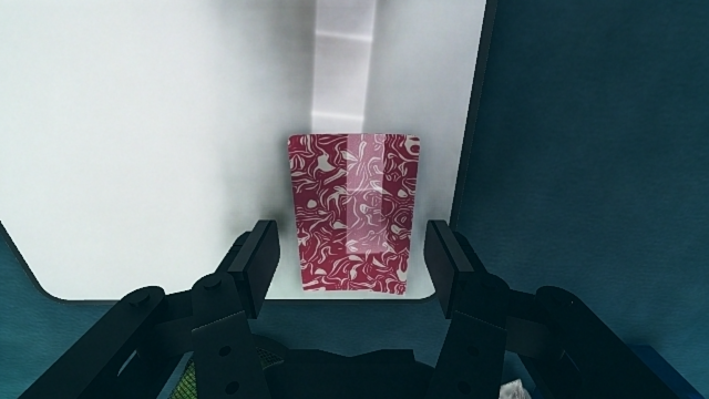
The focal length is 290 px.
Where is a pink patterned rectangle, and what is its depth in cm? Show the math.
Location: (378, 192)
Edge pixels: (296, 214), (413, 214)
Span in pixels = 413 - 296 = 117 px
Physical span ≈ 5.6 cm
Depth = focal length * physical span / span in pixels = 290 * 5.6 / 117 = 13.9 cm
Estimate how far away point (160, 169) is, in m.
0.131
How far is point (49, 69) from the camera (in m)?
0.113
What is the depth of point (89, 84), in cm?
11.5
